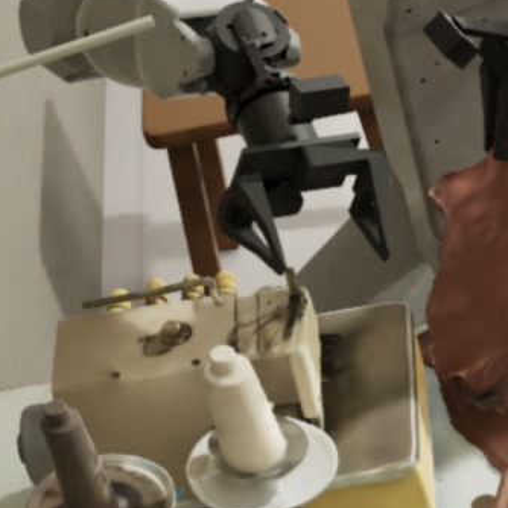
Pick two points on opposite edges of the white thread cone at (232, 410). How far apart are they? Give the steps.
Real size ≈ 4.3 cm
Endpoints: (212, 417), (267, 400)
Size in pixels = √((267 - 212)² + (417 - 400)²) = 58 px
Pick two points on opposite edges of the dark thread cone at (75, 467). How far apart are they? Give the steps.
Real size ≈ 3.5 cm
Endpoints: (56, 477), (98, 457)
Size in pixels = √((98 - 56)² + (477 - 457)²) = 47 px
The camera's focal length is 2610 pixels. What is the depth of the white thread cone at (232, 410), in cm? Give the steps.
Distance from the camera = focal length × real size / size in pixels = 2610 × 4.3 / 58 = 193.5 cm
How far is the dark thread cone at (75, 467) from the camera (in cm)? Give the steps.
Distance from the camera = focal length × real size / size in pixels = 2610 × 3.5 / 47 = 194.4 cm
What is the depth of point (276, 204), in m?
2.11
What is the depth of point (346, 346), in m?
2.29
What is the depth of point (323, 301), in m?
3.02
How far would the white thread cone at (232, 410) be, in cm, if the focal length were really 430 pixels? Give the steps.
Distance from the camera = focal length × real size / size in pixels = 430 × 4.3 / 58 = 31.9 cm
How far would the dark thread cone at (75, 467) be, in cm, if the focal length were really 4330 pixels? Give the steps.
Distance from the camera = focal length × real size / size in pixels = 4330 × 3.5 / 47 = 322.4 cm
